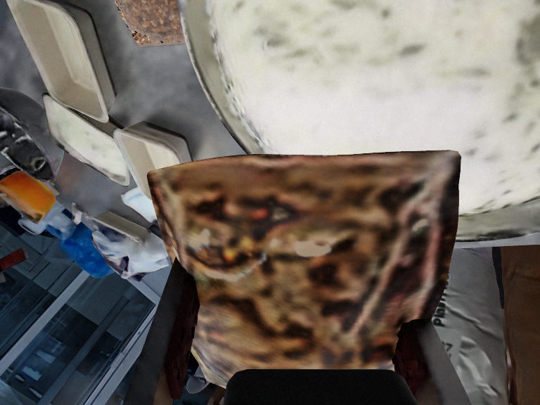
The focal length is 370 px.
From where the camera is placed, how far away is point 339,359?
0.108 m

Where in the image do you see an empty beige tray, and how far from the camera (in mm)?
(68,60), 606 mm

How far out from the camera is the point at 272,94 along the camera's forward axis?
263 mm

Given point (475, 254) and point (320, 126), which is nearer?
point (320, 126)

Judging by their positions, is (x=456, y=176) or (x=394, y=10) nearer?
(x=456, y=176)

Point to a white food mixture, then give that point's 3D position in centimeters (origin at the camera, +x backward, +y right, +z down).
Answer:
(98, 150), at (-67.6, -31.5, -9.5)

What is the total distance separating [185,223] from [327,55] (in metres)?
0.155

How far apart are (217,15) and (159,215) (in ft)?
0.680

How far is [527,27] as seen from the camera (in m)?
0.171

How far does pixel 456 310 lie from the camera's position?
75.9cm

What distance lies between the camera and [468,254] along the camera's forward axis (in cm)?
82.9

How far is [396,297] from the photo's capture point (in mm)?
97

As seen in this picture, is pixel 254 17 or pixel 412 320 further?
pixel 254 17

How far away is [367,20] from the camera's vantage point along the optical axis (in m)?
0.195

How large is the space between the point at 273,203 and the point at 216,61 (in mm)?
255

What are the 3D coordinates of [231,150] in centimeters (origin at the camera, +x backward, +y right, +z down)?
(-58.2, -6.0, -8.3)

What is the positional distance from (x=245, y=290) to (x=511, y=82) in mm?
177

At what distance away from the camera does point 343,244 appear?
0.096m

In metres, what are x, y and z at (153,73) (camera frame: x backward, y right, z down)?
(-0.539, -0.170, -0.189)
